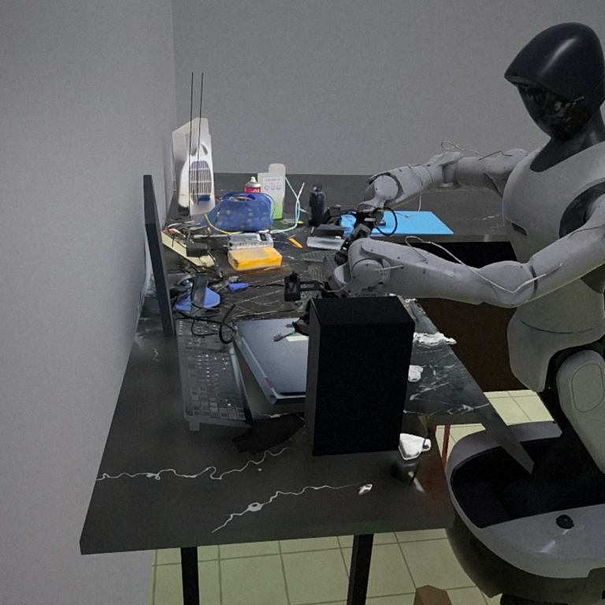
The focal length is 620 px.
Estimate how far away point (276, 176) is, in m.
2.591
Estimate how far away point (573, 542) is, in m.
1.721
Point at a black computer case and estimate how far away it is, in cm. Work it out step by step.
Position in the image: (376, 361)
Opposite edges: (355, 453), (363, 297)
Span in the image = √((363 − 355)² + (453 − 297)²) = 156 px
True span ≈ 31.9 cm
Depth = focal length × true span / span in the image = 620 × 31.9 / 156 = 126.8 cm
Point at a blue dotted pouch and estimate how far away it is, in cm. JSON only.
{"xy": [223, 216], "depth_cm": 243.0}
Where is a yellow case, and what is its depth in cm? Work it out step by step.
Position in the image: (257, 256)
Opposite edges: (228, 260), (281, 256)
Span in the image = √((281 − 228)² + (260 − 256)²) = 53 px
True span ≈ 18.6 cm
Depth = focal length × true span / span in the image = 620 × 18.6 / 53 = 217.6 cm
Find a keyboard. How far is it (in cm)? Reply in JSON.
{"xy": [217, 401], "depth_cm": 137.5}
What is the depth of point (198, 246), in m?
2.104
